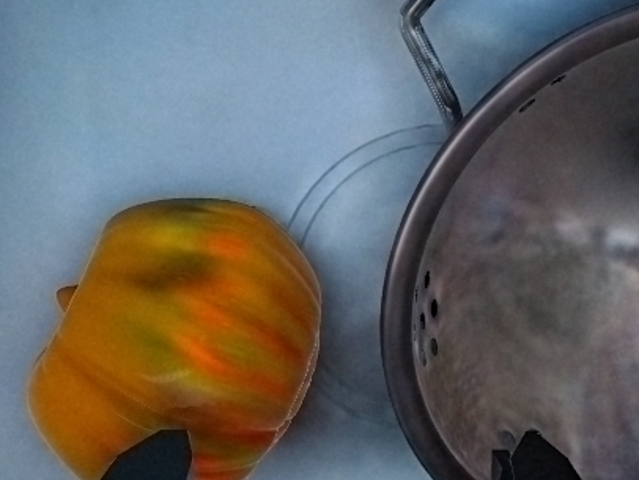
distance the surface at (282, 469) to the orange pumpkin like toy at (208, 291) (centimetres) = 6
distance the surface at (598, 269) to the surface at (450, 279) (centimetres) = 3
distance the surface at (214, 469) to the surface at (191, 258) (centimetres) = 4
